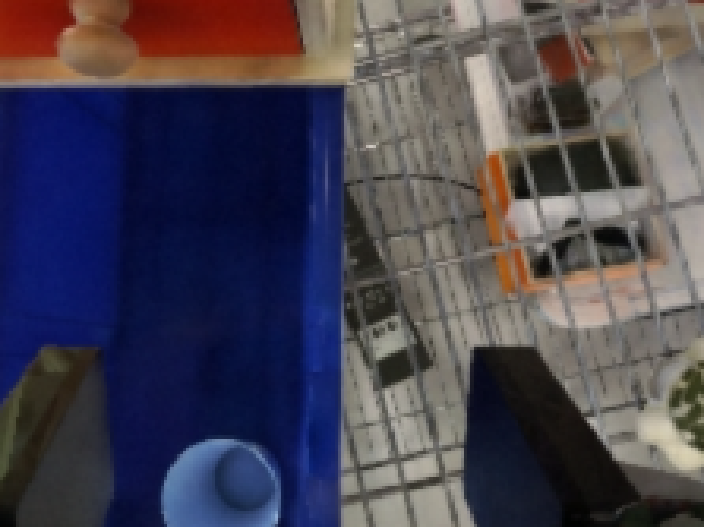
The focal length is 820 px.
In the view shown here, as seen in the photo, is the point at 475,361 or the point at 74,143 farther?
the point at 74,143

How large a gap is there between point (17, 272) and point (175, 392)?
4.77 inches

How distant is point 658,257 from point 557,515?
759 mm

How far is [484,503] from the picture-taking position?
0.101 metres

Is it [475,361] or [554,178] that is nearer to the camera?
[475,361]

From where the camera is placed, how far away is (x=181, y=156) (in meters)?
0.427

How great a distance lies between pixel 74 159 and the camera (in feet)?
1.207

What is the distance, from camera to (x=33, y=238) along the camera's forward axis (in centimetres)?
33.0

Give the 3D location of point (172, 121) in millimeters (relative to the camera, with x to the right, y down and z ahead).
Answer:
(-97, -76, 430)

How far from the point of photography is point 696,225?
0.845 metres

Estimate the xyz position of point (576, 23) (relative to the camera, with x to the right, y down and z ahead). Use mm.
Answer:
(122, -132, 463)

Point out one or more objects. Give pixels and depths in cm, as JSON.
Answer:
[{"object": "light blue cup", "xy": [228, 487], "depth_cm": 40.3}, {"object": "toy turtle", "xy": [699, 402], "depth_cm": 38.5}]

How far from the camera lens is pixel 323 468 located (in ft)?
0.909

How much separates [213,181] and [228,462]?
14.3 cm

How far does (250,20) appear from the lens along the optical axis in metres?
0.256

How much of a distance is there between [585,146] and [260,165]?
451 mm

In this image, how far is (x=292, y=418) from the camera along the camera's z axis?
1.343 feet
